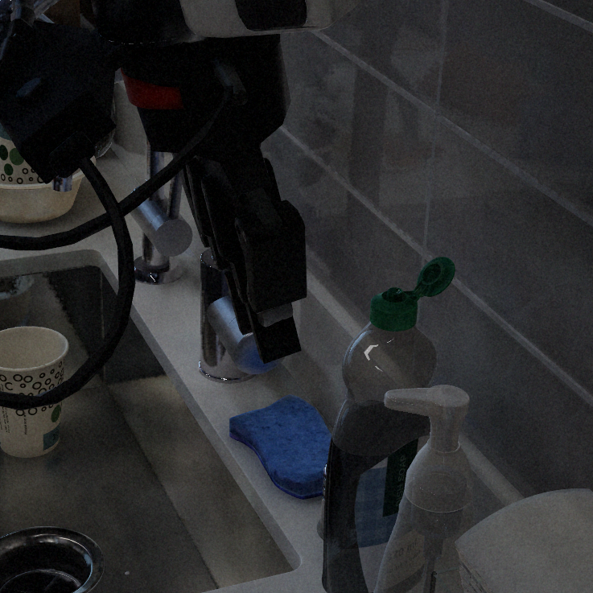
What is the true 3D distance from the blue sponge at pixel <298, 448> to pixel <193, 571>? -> 0.221 m.
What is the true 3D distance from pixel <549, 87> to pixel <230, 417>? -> 0.464 m.
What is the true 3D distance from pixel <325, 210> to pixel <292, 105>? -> 0.101 m.
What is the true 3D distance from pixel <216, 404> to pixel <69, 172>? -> 0.613 m.
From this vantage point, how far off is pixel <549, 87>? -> 0.755 m.
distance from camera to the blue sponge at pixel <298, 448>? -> 1.041 m.
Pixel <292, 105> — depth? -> 1.118 m.
